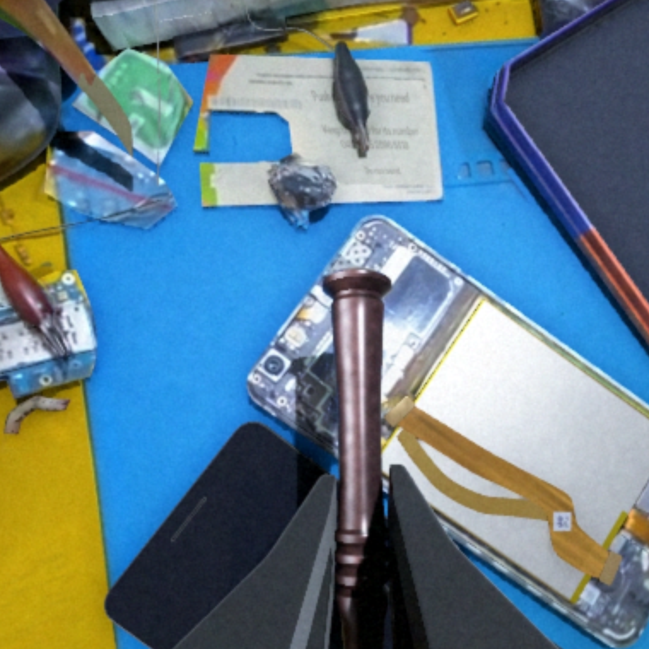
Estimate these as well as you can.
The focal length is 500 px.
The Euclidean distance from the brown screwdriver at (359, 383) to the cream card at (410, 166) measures 10 cm.
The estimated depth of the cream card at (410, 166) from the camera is 18 cm.
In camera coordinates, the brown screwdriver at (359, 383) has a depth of 11 cm.
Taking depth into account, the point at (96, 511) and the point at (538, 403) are 15 cm apart.
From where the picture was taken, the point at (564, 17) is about 19 cm away.
